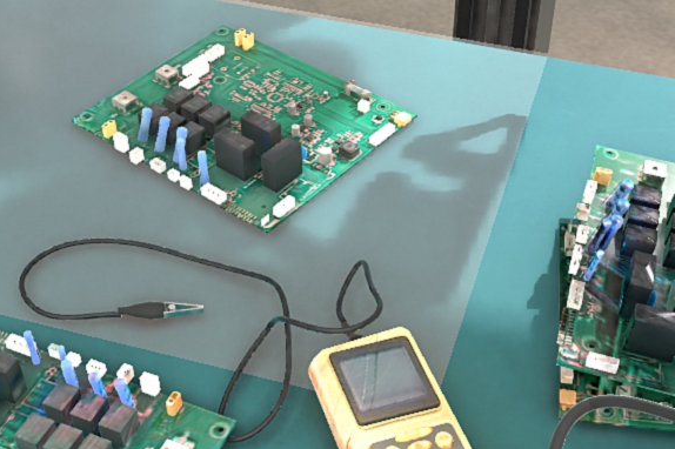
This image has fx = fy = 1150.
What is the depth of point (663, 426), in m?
0.652
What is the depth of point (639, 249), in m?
0.702
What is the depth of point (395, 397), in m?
0.637
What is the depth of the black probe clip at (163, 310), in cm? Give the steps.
Real size ≈ 5.4 cm
Edges: (117, 310), (203, 310)
Size in pixels = 203 - 117 = 86 px
Distance = focal length × real size / size in pixels = 1150 × 5.4 / 86 = 72.2 cm
